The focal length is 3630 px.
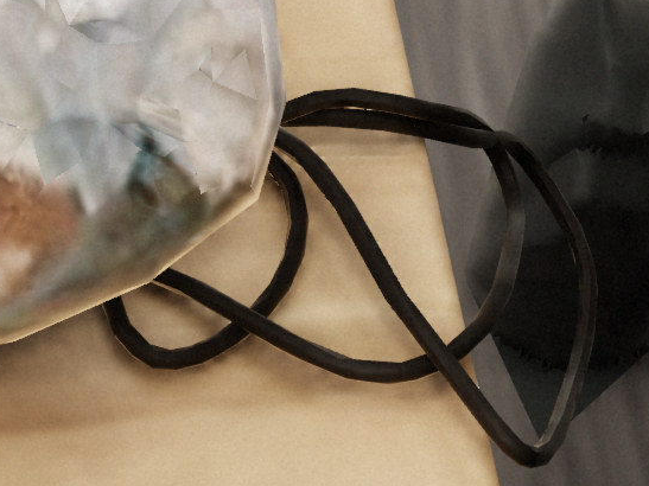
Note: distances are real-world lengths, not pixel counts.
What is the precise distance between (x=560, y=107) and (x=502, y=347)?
24.4 centimetres

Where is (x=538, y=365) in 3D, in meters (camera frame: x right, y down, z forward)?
(0.119, 0.068, 2.021)

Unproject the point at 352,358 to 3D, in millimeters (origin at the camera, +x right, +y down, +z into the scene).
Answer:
(5, 19, 581)

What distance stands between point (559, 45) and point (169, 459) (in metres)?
1.30

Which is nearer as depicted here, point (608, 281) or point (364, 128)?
point (364, 128)

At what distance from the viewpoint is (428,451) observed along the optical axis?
1.856ft

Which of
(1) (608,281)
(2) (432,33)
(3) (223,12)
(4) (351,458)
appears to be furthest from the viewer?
(2) (432,33)

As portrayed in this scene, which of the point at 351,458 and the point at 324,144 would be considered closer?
the point at 351,458

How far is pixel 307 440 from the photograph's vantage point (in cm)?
56.7

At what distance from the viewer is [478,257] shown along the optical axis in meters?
1.98

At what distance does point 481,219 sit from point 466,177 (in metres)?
0.15

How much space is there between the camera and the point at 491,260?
194.1 centimetres

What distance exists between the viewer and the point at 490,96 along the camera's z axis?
220.0cm

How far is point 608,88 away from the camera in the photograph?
5.908 feet

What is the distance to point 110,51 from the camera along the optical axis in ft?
1.71

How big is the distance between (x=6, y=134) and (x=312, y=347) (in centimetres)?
6.8

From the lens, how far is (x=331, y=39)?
640 mm
